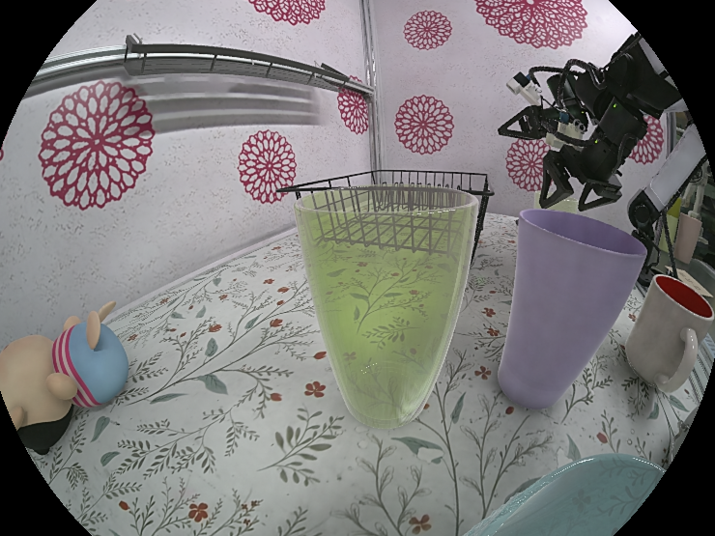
[request] Depth to the black dish rack located at <480, 224>, please. [meters] Leave out the unit.
[reply] 0.317
[request] Depth estimate for the white cup located at <635, 337>, please. [meters] Leave out the unit.
[reply] 0.134
[request] Estimate the camera's range to the tall green clear cup located at <414, 276>. [meters] Leave out the unit.
[reply] 0.086
